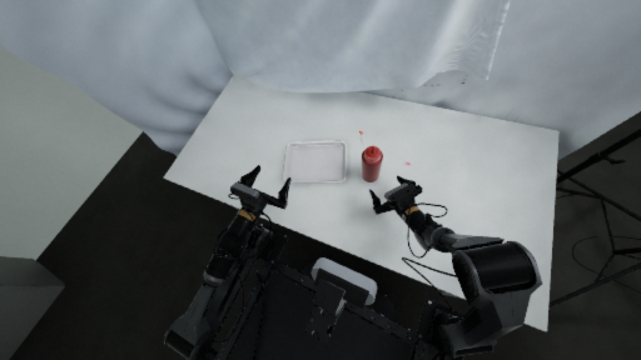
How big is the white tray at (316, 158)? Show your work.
Actual size ≈ 25.9 cm
Edges: (284, 163), (346, 160)
Size in the image = √((346 − 284)² + (163 − 160)²) = 62 px
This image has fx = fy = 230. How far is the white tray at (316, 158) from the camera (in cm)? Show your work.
Distance = focal length × actual size / size in the image = 230 × 25.9 / 62 = 96.1 cm
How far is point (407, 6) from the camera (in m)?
0.617
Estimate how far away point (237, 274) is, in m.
0.652
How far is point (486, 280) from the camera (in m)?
0.337
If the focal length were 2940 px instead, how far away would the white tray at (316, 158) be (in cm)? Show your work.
Distance = focal length × actual size / size in the image = 2940 × 25.9 / 62 = 1228.2 cm
